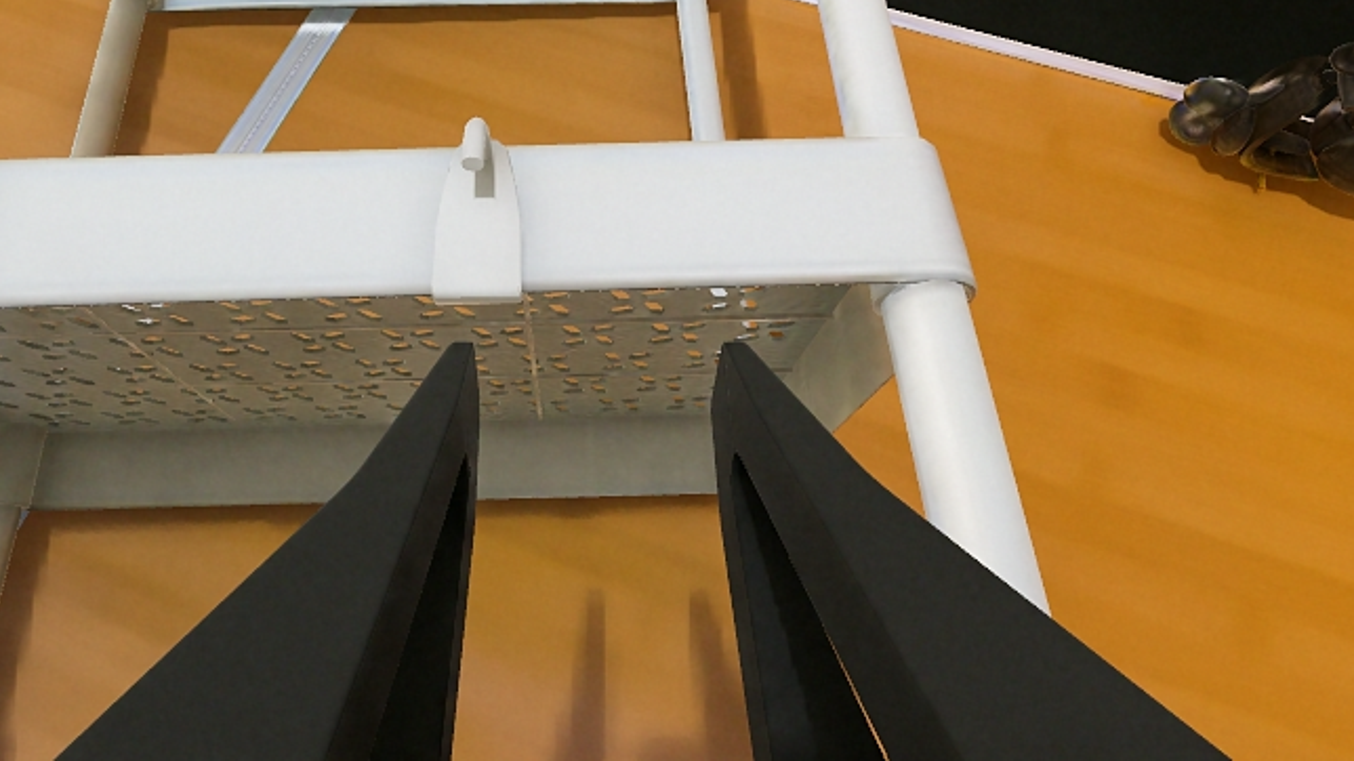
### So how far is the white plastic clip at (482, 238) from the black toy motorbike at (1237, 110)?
0.406 metres

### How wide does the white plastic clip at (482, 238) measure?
0.016 metres

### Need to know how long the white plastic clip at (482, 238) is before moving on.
0.036 metres

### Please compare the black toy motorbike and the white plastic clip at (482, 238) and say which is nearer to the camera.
the white plastic clip

